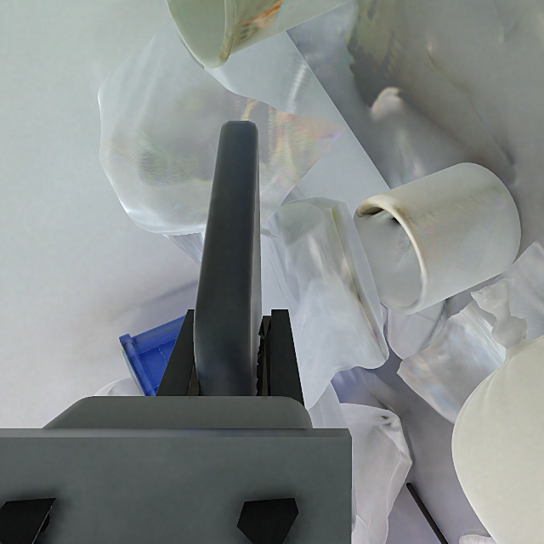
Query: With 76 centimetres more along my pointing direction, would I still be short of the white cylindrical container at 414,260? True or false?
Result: false
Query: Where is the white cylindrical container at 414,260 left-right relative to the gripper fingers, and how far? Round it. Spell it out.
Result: right thirteen centimetres
